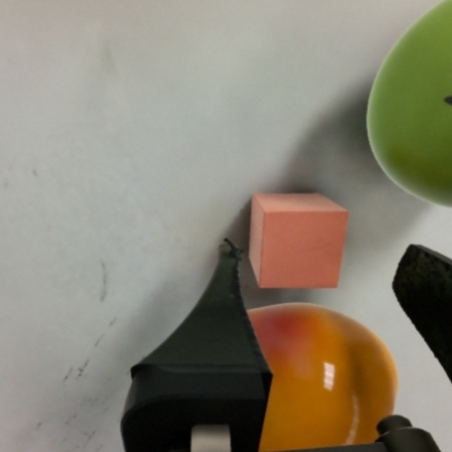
- In the wrist camera image, what side-to-side and up-down translation aligns the tool tip with the light red cube at pixel (288, 224)? A rough figure will do. Reply in plain English.
- For the TCP to aim directly at the light red cube at pixel (288, 224), the required in-plane correction is 1 cm left and 1 cm up.
- In the wrist camera image, what side-to-side and up-down translation aligns the tool tip with the point at (24, 23)? A rough figure will do. Reply in plain English.
- For the TCP to aim directly at the point at (24, 23), the required in-plane correction is 12 cm left and 8 cm up.
- In the wrist camera image, what side-to-side and up-down translation aligns the tool tip with the point at (202, 92)? A rough figure will do. Reply in plain English.
- For the TCP to aim directly at the point at (202, 92), the required in-plane correction is 4 cm left and 5 cm up.
- In the wrist camera image, what side-to-side and up-down translation aligns the tool tip with the point at (236, 179)? A rough figure will do. Reply in plain English.
- For the TCP to aim directly at the point at (236, 179), the required in-plane correction is 3 cm left and 1 cm up.
- How far in front of the end effector tip, along its axis, is the point at (202, 92)? A rough figure will do. Reply in plain English.
- Along the gripper's pointing direction, the point at (202, 92) lies ahead of the fingertips by 6 cm.
- By how much should the gripper move forward to bring its tips level with the point at (236, 179)? A rough figure will do. Reply in plain English.
- Along the tool axis, the point at (236, 179) sits beyond the tool tip by 5 cm.
- What forward distance along the approach axis separates the fingertips from the point at (24, 23)? A rough figure will do. Reply in plain English.
- Only counting the approach direction, the point at (24, 23) is forward of the fingertip plane by 6 cm.
